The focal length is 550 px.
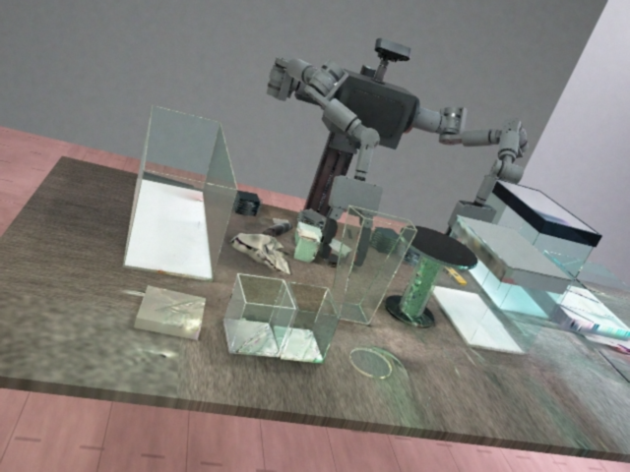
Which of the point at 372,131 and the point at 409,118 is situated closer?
the point at 372,131

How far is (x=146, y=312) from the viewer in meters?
1.354

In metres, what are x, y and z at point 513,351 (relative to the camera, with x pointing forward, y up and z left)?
(1.824, -0.381, -0.654)

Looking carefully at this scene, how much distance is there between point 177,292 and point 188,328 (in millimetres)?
155

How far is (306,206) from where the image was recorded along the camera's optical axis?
2770mm

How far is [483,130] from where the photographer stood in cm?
237.1

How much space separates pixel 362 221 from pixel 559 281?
674mm

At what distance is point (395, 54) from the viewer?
2263mm

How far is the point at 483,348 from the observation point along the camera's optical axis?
1792 mm

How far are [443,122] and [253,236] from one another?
3.548ft

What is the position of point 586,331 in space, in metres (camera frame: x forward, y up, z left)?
(2.174, -0.377, -1.065)

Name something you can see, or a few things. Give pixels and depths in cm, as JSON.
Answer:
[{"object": "tall clear glass vase", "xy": [376, 267], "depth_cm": 162.4}, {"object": "round glass stand", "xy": [422, 278], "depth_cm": 176.6}, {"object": "small glass tank", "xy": [311, 329], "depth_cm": 138.9}, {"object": "flat rectangular block", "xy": [166, 315], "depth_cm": 136.9}]

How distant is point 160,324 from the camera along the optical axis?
1338mm

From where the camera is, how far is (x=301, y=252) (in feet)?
6.360

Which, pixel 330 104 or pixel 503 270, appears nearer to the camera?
pixel 503 270

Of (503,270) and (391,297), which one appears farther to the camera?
(391,297)

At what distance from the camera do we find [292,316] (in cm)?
136.2

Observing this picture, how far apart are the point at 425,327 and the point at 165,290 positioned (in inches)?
32.88
